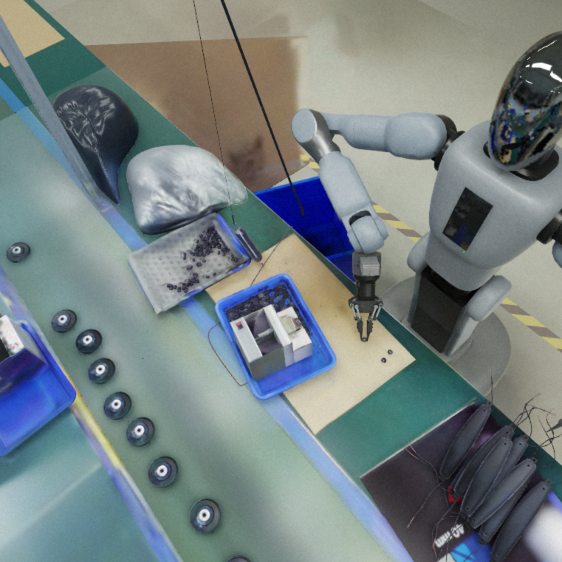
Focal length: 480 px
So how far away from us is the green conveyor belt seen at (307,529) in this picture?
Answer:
3.7 ft
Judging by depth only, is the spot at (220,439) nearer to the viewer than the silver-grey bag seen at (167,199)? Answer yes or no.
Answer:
Yes
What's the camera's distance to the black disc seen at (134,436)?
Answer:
4.1 ft
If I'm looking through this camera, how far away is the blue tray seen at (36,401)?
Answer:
4.3 ft
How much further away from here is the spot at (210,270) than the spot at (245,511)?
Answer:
1.2 ft
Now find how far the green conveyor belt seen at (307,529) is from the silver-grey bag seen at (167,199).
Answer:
3.5 ft
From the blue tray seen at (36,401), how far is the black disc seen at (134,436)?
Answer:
1.0 ft
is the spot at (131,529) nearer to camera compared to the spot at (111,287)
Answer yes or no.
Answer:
Yes
